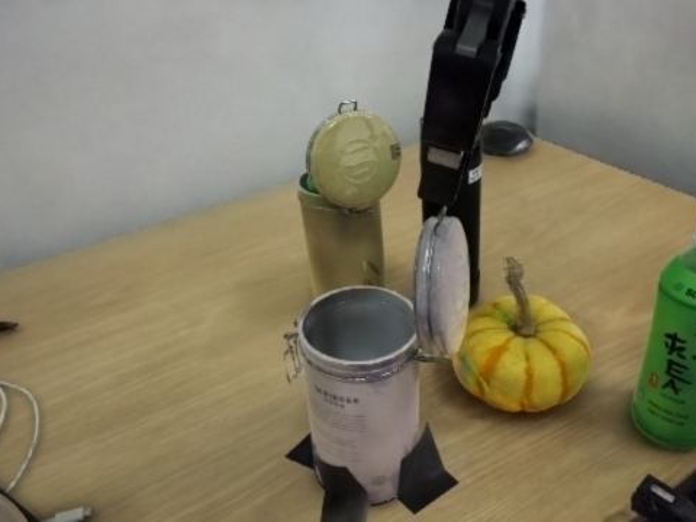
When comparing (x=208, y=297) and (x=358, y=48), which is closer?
(x=208, y=297)

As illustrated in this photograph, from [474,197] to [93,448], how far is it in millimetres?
440

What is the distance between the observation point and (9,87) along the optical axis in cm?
86.9

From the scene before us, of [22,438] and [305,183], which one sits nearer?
[22,438]

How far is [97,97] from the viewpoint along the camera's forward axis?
93.0 cm

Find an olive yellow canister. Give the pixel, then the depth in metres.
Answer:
(354, 174), 0.593 metres

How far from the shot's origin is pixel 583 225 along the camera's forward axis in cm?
84.2

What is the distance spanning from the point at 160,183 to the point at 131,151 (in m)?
0.07

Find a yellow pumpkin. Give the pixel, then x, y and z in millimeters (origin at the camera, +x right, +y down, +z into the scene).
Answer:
[538, 335], at (174, 68, 557)

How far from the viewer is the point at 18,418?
0.63 meters

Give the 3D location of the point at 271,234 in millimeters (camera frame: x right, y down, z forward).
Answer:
(-110, -39, 902)

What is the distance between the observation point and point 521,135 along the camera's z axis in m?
1.07

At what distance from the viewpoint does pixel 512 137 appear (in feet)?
3.50

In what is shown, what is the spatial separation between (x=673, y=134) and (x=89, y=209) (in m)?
0.91

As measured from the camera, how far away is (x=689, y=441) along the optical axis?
50.2 centimetres

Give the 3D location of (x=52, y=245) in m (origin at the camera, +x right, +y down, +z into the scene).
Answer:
(-0.458, -0.024, 0.988)

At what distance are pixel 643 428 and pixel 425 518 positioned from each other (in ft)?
0.68

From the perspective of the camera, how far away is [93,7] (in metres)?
0.88

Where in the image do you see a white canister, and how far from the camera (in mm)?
(357, 331), 512 mm

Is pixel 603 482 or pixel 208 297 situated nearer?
pixel 603 482
